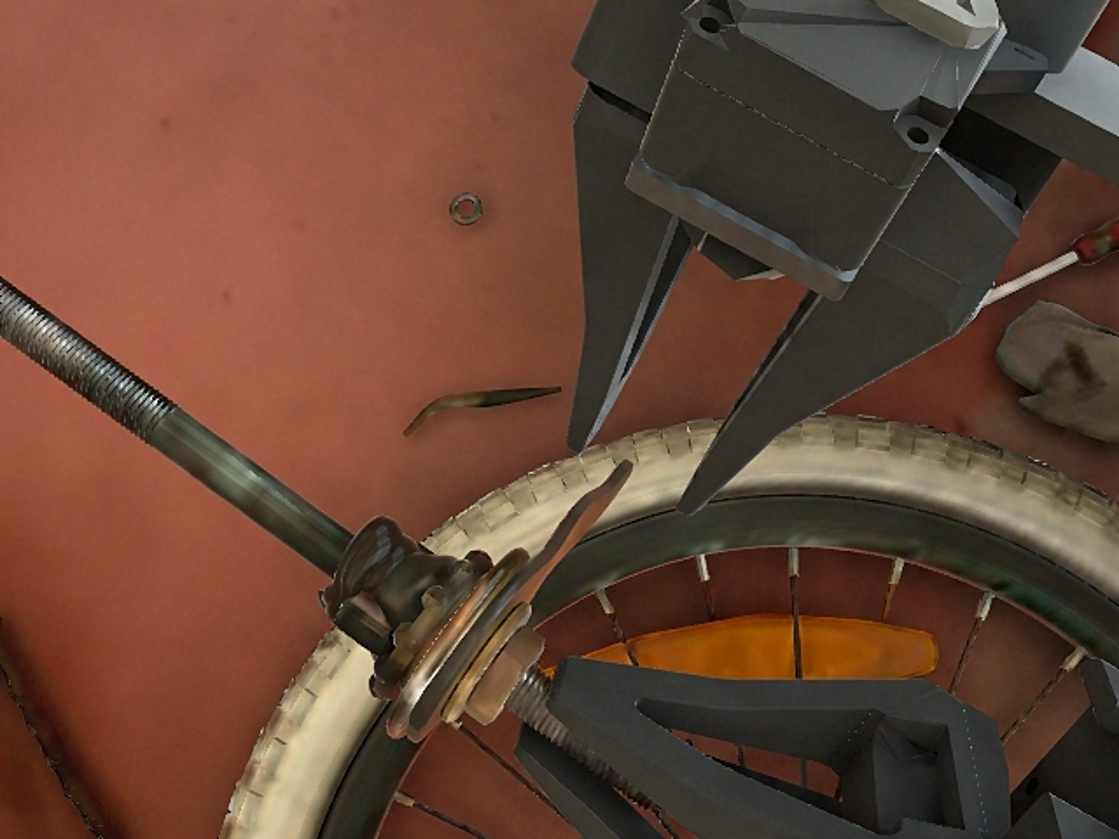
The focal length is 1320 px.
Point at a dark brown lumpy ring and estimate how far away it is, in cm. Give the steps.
Pixel: (373, 540)
Endpoints: (318, 601), (401, 530)
Apparent size = √((401 - 318)² + (601 - 530)²) = 109 px
True size ≈ 2.1 cm
Distance from the camera = focal length · true size / apparent size = 1320 · 2.1 / 109 = 25.4 cm
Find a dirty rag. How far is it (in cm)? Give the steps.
Pixel: (1062, 345)
Endpoints: (1049, 421), (1085, 318)
Apparent size = √((1085 - 1049)² + (421 - 318)²) = 109 px
True size ≈ 3.7 cm
Distance from the camera = focal length · true size / apparent size = 1320 · 3.7 / 109 = 44.8 cm
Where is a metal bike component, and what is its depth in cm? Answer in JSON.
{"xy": [469, 656], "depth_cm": 22.5}
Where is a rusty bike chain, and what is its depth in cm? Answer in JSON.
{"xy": [62, 761], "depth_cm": 46.2}
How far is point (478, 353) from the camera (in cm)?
48.7
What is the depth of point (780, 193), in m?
0.127
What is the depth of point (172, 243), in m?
0.500
